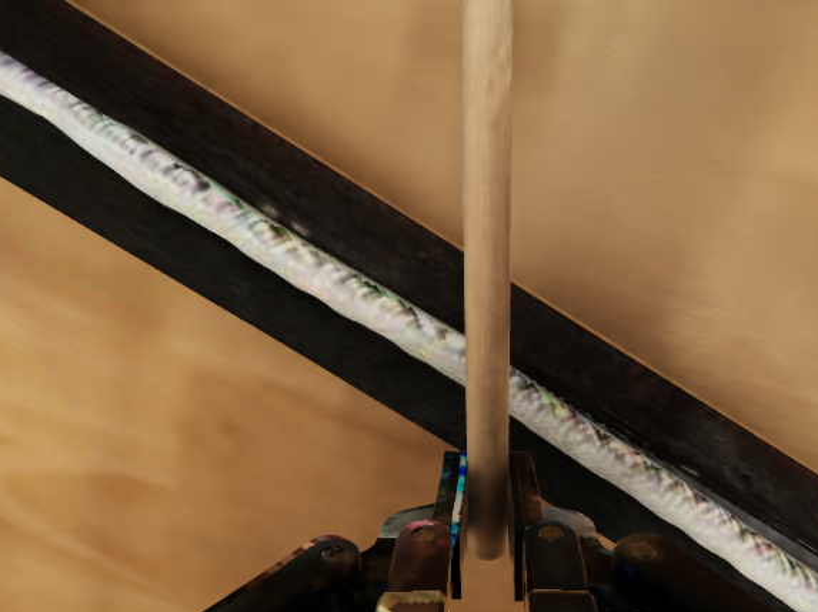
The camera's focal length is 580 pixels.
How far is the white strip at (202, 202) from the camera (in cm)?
20.6
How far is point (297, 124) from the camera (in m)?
0.248
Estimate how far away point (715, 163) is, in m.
0.239
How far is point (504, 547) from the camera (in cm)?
16.7
